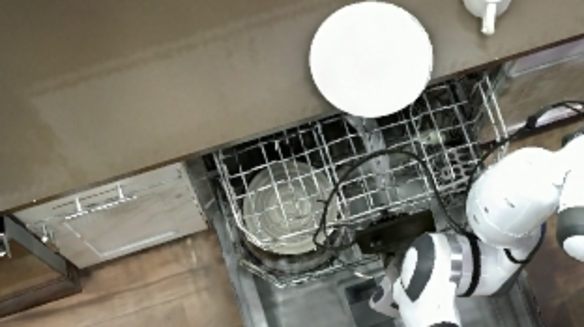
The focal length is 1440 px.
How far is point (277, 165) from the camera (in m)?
2.918
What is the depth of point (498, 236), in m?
2.077
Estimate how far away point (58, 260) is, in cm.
298.3
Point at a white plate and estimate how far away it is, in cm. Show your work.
Location: (356, 51)
Endpoints: (327, 17), (411, 101)
Size in pixels = sqrt((411 - 327)**2 + (101 - 17)**2) = 119 px
Actual size ~ 20.1 cm
Distance from the camera = focal length * actual size / size in pixels = 1440 * 20.1 / 119 = 243.2 cm
